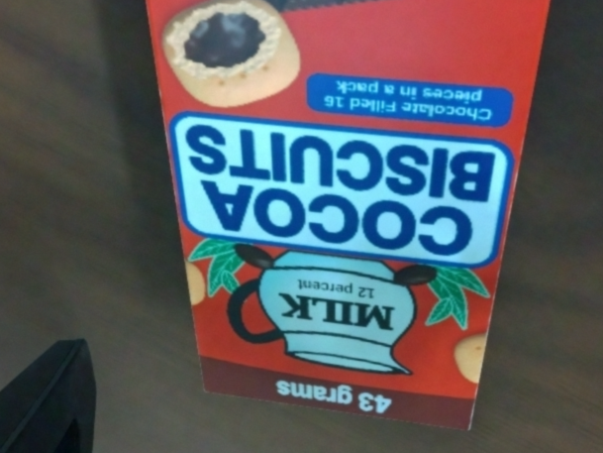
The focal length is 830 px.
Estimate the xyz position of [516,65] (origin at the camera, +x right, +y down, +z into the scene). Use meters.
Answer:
(0.035, -0.026, 0.134)

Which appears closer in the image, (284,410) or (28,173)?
(28,173)

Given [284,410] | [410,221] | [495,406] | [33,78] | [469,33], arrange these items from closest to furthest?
[469,33]
[410,221]
[33,78]
[495,406]
[284,410]

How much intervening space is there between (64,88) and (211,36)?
7.3 centimetres

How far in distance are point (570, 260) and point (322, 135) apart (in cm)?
8.7

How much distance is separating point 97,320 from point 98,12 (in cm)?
10.7

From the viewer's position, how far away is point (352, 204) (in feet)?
0.521

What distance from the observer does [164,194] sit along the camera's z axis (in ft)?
0.711

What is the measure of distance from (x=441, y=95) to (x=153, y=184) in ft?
0.323

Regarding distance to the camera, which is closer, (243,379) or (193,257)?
(193,257)

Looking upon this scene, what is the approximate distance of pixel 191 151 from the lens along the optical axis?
0.519 feet

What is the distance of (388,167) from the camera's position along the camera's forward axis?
5.96 inches

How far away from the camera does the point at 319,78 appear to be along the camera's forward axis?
0.466 feet

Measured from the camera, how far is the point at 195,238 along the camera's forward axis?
0.173 metres

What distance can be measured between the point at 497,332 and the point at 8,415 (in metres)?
0.150

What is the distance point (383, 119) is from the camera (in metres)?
0.145

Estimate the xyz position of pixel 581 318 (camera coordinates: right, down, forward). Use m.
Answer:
(0.073, 0.024, 0.217)

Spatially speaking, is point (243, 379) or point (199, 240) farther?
point (243, 379)

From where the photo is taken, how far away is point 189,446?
292 millimetres

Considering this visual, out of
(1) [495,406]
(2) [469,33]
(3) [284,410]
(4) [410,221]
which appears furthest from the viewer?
(3) [284,410]

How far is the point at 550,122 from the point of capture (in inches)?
7.11

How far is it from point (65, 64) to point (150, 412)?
0.135 m

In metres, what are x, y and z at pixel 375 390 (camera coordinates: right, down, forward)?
(0.017, 0.038, 0.194)
